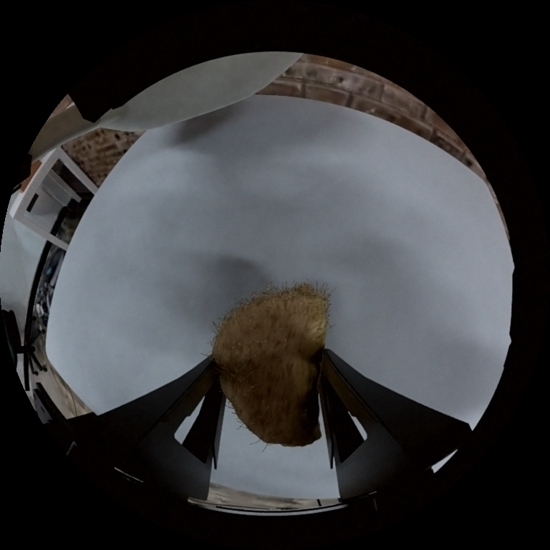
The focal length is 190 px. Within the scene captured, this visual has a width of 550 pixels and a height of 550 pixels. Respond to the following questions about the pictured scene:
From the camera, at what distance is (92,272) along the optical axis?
0.513ft

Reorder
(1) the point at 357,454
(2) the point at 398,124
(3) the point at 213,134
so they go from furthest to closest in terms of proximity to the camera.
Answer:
(2) the point at 398,124 > (3) the point at 213,134 > (1) the point at 357,454

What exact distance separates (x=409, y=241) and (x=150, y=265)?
266 mm

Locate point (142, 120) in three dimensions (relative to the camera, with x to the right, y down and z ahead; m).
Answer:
(-0.121, -0.141, 0.101)

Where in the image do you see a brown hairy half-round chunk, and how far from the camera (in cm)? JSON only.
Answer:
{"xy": [286, 384], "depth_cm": 8.0}

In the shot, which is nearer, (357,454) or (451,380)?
(357,454)

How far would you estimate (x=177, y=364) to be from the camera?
0.434 ft

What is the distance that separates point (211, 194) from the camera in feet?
0.593

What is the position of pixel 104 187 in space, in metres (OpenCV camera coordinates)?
(-0.281, -0.143, 0.199)

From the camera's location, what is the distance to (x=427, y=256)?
0.527ft

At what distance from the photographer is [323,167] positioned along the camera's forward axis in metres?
0.193

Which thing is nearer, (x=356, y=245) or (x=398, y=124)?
(x=356, y=245)

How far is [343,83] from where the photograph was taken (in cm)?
26.6

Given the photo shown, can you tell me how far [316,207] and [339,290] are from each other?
83 millimetres

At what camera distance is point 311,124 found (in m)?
0.224

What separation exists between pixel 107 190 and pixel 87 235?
8.3cm

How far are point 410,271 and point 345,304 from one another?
0.270 ft

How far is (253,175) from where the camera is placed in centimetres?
18.8
